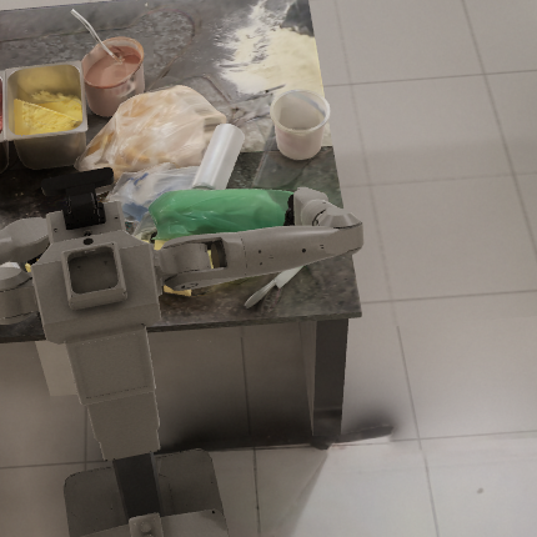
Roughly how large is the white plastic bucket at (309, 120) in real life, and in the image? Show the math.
Actual size: about 23.3 cm
Opposite edges: (299, 88), (299, 159)
Size in pixels = 159 - 88 = 71 px
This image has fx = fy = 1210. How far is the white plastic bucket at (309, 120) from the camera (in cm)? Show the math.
Depth = focal length * actual size / size in pixels = 1210 * 23.3 / 71 = 397.1 cm
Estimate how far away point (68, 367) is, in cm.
436.7
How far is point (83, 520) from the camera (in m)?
3.912
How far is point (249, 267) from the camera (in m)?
2.954
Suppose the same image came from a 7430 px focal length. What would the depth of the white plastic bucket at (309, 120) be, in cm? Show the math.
Depth = focal length * actual size / size in pixels = 7430 * 23.3 / 71 = 2438.3 cm
